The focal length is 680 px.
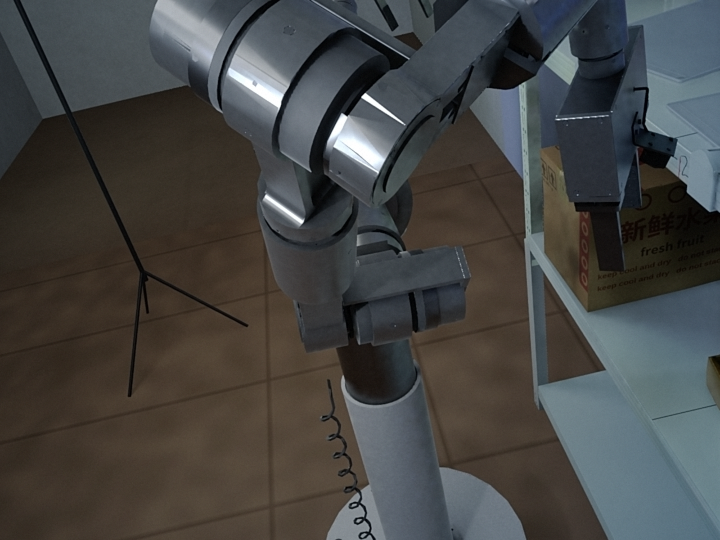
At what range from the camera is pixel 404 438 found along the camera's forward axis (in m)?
1.323

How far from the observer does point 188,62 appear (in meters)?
0.340

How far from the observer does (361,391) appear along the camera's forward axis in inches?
49.93

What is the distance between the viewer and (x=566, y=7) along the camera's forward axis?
0.379m

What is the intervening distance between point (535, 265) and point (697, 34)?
82.5 cm

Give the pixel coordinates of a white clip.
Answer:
[702,176]

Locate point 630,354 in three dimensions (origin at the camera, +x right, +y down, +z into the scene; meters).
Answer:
(0.585, 0.183, 1.466)

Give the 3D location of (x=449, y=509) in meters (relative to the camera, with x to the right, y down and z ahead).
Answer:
(0.230, 0.619, 1.752)

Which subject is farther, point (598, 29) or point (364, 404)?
point (364, 404)

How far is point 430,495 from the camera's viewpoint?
145.1 centimetres

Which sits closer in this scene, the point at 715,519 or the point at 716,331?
the point at 715,519

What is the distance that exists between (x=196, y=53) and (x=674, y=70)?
1058 mm

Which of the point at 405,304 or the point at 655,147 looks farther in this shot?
the point at 405,304

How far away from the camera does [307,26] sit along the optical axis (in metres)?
0.321

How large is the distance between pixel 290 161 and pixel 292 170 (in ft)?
0.036

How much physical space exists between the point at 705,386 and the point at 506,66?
1.193 meters

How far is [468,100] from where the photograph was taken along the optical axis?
0.380 metres

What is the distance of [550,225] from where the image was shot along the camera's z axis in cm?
171.6
